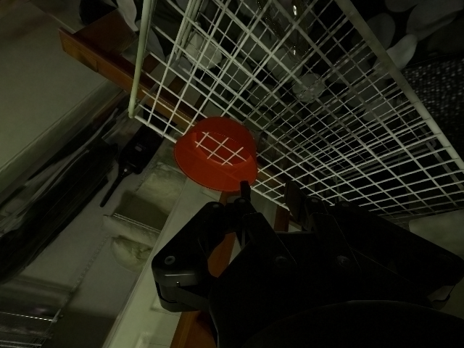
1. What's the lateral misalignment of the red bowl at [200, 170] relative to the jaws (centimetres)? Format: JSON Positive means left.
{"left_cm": 8.5}
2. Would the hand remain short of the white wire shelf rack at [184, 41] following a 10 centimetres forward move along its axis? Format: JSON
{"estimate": true}
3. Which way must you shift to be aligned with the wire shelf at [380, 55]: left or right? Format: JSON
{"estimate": "right"}
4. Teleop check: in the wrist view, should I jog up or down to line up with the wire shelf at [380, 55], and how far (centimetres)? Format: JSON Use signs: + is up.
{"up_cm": 11.5}
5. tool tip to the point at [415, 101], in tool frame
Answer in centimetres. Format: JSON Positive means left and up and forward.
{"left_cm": -14.3, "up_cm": 7.9, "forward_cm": 2.7}
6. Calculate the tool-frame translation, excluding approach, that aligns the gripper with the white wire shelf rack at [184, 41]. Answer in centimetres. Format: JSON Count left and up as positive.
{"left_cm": 12.0, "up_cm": 18.7}
